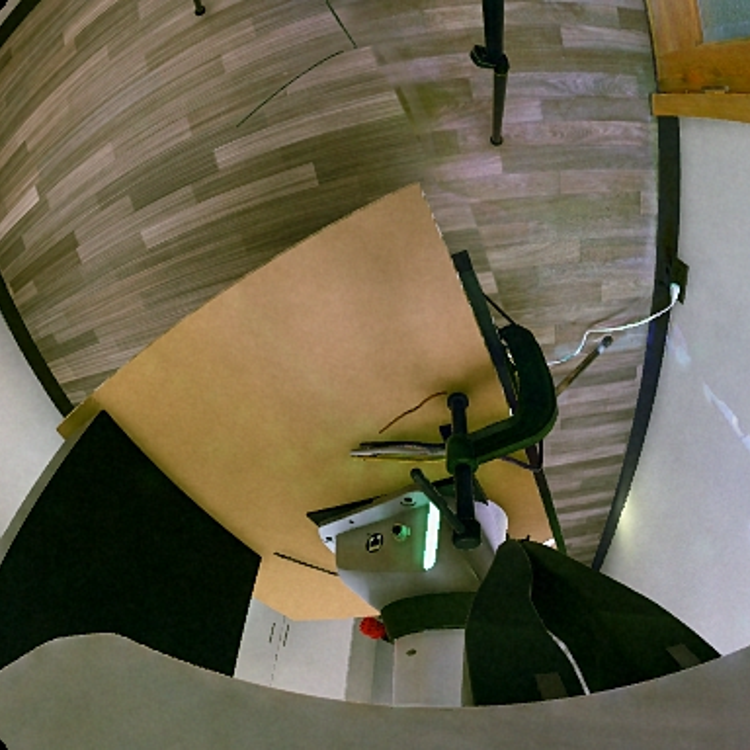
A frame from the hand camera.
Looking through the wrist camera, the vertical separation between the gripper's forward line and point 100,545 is 3.5 inches down.
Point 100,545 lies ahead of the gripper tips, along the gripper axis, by 4.9 inches.
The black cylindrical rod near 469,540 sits 2.7 inches from the gripper's fingertips.
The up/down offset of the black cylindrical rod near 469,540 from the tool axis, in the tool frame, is 0.6 inches down.
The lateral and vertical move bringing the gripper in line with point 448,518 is 1.0 inches to the left and 0.1 inches up.
